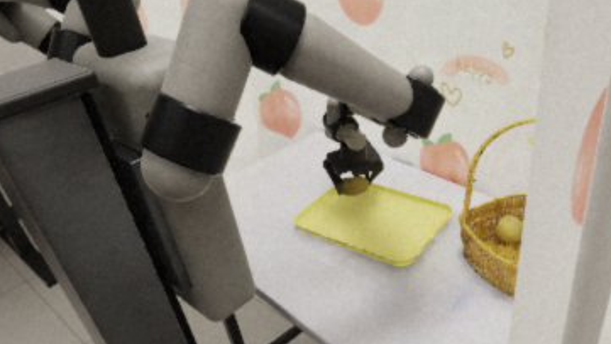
The camera's distance to the yellow wicker handbasket at (489,263) comes out to 33.1 inches.
Of the yellow tray at (417,221) and pixel (275,33), the one farther from the camera is the yellow tray at (417,221).
Depth comparison of pixel (168,163) and pixel (21,241): the farther is pixel (21,241).
The range from the camera to pixel (352,156) is 41.3 inches.
Pixel (253,341) lies at roughly 72.4 inches from the camera.
